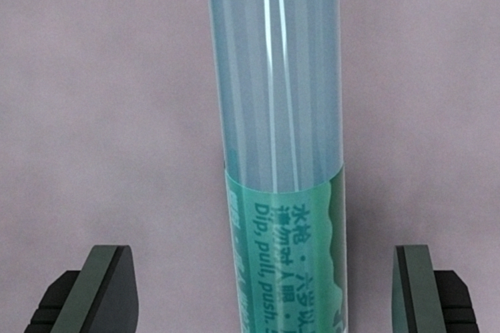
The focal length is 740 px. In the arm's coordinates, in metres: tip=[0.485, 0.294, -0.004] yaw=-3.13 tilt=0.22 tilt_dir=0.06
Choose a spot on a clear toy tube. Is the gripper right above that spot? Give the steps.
Clear toy tube: at (294, 96)
Spot straight below the gripper: (275, 259)
Gap right in the picture ≈ 0.005 m
Gap up in the picture ≈ 0.041 m
Picture right, in the arm's axes = (cos(yaw), sin(yaw)) = (cos(-3.13), sin(-3.13)) = (-1.000, -0.012)
Picture up, in the arm's axes = (-sin(yaw), cos(yaw)) = (0.012, -1.000)
Move = gap right × picture right + gap up × picture up = 0.005 × (-1.000, -0.012) + 0.041 × (0.012, -1.000) = (-0.005, -0.041) m
Goal = tip + move = (0.485, 0.294) + (-0.005, -0.041) = (0.480, 0.253) m
Length of the move = √((-0.005)² + (-0.041)²) = 0.041 m
Lined up (within 0.02 m)? 0.041 ≥ 0.02, so no
